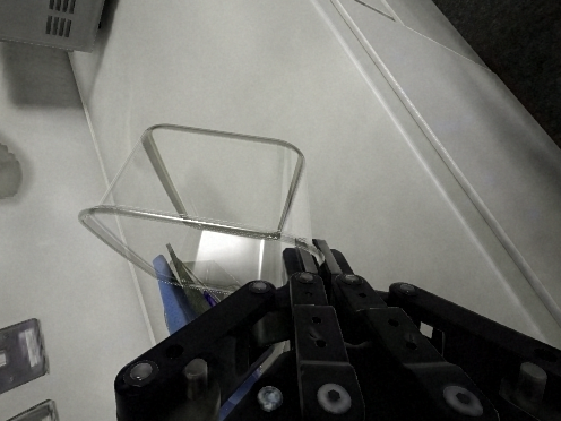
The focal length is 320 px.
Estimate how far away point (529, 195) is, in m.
0.347
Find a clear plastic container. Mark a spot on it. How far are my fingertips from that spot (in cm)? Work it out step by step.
Where the fingertips would meet: pixel (307, 256), depth ≈ 16.7 cm
Clear plastic container: pixel (257, 194), depth ≈ 13.3 cm
Ahead = object depth - fingertip depth = 13.3 - 16.7 = -3.4 cm
Right of the fingertips ≈ -2.6 cm
Down from the fingertips ≈ -3.4 cm
Distance = √(ahead² + right² + down²) = √((-3.4)² + (-2.6)² + (-3.4)²) = 5.5 cm
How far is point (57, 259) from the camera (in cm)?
57.9
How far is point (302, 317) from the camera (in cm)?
9.1
